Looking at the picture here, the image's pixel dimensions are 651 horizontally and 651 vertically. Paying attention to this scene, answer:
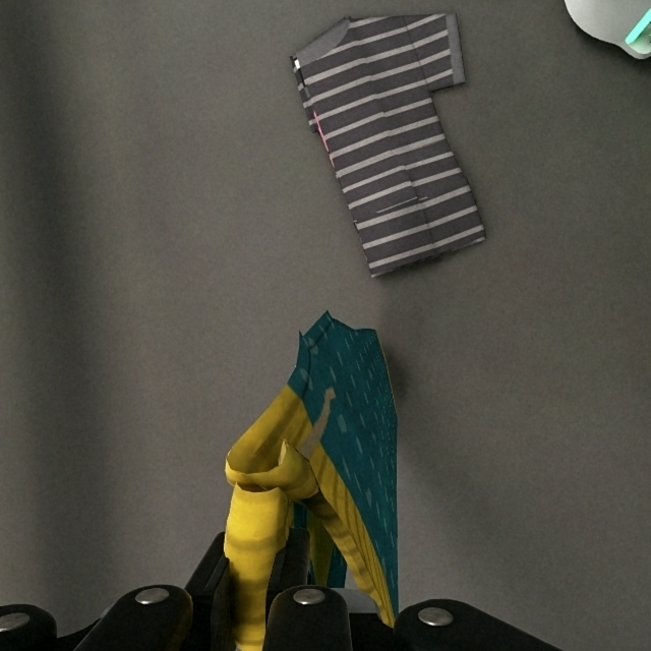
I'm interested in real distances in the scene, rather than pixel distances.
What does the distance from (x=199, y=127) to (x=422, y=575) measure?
2.211 feet

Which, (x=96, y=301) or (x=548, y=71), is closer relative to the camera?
(x=548, y=71)

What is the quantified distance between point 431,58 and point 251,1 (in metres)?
0.271

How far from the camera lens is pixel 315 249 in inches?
28.04

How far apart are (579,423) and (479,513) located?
16.6 centimetres

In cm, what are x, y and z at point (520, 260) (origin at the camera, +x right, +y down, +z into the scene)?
(24.7, -8.2, 66.9)

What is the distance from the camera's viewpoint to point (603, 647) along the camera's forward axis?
2.073 ft

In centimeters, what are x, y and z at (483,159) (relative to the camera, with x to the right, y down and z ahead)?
(20.5, -21.5, 68.2)

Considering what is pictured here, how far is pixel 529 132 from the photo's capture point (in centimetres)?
67.5

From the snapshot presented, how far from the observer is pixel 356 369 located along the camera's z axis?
33.0 centimetres

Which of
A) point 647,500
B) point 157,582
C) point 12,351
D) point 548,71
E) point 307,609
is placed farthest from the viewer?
point 12,351

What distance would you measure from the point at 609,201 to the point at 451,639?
2.308 feet

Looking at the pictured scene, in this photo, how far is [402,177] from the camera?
2.201 ft

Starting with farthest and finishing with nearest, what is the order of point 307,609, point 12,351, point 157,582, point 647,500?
point 12,351
point 157,582
point 647,500
point 307,609

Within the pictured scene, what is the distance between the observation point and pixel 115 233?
76.1cm

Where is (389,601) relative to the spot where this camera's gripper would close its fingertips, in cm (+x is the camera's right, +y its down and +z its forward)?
(3.4, 2.8, 4.1)

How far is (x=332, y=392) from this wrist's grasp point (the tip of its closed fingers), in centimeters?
10.8

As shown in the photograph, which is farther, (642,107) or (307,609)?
(642,107)

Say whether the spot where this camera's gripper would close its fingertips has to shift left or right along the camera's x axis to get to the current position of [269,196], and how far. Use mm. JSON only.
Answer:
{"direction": "left", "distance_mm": 63}

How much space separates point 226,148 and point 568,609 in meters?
0.742

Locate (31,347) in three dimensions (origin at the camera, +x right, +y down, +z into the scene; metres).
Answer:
(-0.432, 0.032, 0.774)

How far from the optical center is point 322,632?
0.071 m

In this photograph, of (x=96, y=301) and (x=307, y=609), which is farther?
(x=96, y=301)

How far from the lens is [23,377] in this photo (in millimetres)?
774

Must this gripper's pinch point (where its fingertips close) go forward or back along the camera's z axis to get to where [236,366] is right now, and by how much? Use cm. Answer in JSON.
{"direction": "forward", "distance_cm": 59.8}

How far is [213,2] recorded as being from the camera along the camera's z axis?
0.754m

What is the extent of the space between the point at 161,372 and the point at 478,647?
71.8 centimetres
